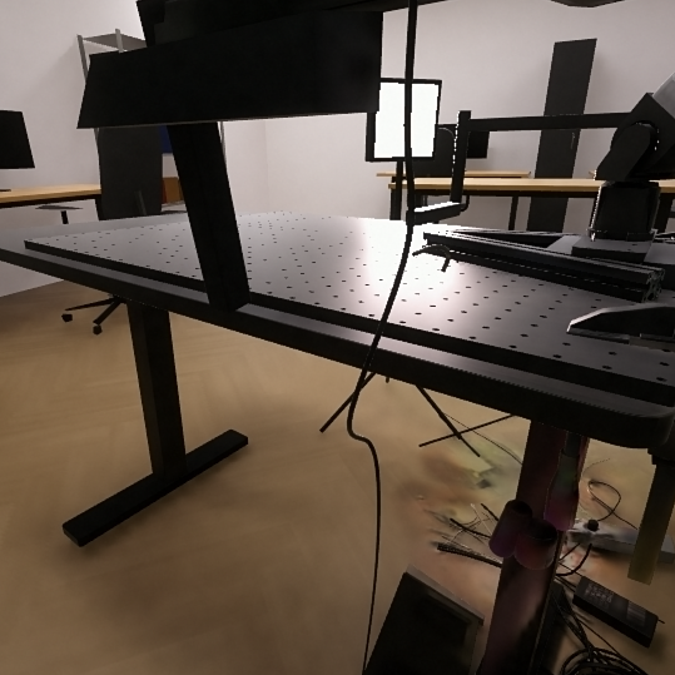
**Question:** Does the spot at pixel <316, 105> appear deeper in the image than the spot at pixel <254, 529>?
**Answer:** no

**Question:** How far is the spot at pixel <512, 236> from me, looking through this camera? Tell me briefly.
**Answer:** Its depth is about 68.9 centimetres.

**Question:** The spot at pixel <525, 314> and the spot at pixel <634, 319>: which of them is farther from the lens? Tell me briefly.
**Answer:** I think the spot at pixel <525, 314>.

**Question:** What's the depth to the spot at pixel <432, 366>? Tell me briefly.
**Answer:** Close to 34.9 centimetres.

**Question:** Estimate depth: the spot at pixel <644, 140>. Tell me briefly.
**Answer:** Maybe 49.5 centimetres.

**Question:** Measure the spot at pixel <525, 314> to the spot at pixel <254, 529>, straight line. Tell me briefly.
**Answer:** Estimated: 103.7 centimetres.

